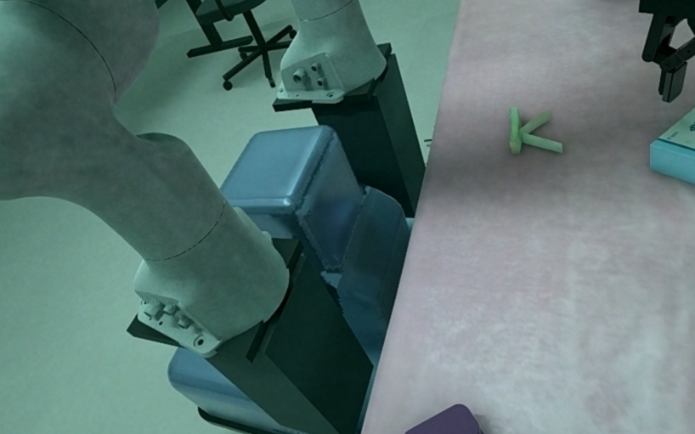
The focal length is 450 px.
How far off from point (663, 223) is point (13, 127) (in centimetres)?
56.9

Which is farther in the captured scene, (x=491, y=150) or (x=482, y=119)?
(x=482, y=119)

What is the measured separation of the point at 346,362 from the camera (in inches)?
28.29

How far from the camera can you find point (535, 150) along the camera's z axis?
1.956ft

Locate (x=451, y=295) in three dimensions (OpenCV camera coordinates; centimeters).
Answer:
(11.0, 8.4, 49.1)

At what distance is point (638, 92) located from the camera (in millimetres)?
610

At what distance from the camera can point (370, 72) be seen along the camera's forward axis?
0.819 metres

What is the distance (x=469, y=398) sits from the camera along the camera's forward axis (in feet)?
1.363

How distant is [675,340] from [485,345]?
0.493 ft

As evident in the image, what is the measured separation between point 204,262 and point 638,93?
0.581m

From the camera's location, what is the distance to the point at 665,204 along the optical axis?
0.489 metres

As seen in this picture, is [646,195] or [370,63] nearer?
[646,195]

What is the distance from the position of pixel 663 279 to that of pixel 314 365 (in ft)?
1.354

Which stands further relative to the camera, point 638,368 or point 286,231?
point 286,231

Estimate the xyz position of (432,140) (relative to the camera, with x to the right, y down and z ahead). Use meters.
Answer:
(0.126, -0.114, 0.680)

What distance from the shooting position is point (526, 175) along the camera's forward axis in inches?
22.56

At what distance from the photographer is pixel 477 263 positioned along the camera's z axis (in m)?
0.509
